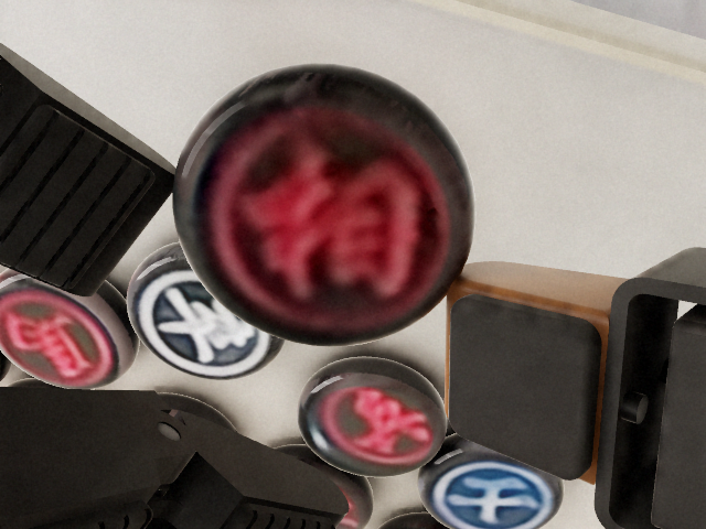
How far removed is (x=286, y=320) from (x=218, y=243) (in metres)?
0.016

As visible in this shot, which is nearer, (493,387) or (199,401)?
(493,387)

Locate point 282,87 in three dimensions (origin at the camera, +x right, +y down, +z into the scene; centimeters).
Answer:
(-0.9, -2.3, 8.4)

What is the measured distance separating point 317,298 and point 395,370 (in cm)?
8.8

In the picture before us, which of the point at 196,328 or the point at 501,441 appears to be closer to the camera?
the point at 501,441

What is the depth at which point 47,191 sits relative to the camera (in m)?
0.083

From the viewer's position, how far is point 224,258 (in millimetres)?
97

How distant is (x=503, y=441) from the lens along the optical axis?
90mm

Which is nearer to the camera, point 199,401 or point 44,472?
point 44,472

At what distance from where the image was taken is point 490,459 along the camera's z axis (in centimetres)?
19.0

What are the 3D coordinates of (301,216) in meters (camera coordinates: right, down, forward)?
(-0.007, -0.007, 0.092)

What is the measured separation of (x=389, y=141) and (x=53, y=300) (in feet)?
0.429

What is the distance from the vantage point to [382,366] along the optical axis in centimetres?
18.2

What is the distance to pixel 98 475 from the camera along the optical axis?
71 millimetres

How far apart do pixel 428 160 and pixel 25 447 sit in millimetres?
58

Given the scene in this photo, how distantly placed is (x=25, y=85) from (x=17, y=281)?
0.114 metres

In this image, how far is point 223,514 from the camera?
0.091 metres

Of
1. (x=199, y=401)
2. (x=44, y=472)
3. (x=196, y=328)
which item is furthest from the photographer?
(x=199, y=401)

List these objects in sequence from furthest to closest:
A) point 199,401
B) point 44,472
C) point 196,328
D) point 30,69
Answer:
point 199,401
point 196,328
point 30,69
point 44,472

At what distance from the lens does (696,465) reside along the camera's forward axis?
7.4 cm

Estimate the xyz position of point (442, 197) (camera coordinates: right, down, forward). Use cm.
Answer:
(1.2, -0.9, 8.9)

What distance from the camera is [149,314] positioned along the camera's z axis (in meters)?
0.176
